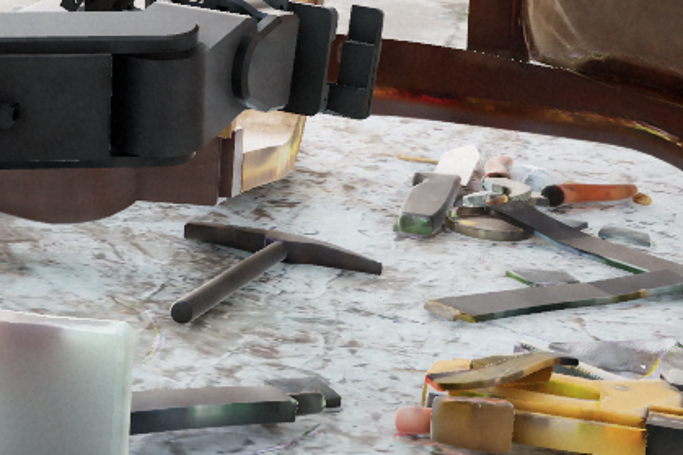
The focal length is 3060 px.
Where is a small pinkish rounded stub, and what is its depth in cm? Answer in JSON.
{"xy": [418, 419], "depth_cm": 179.8}
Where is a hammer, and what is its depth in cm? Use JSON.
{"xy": [304, 251], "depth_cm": 213.8}
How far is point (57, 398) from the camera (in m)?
0.771
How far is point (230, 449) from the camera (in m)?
1.746
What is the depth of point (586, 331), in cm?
205.3
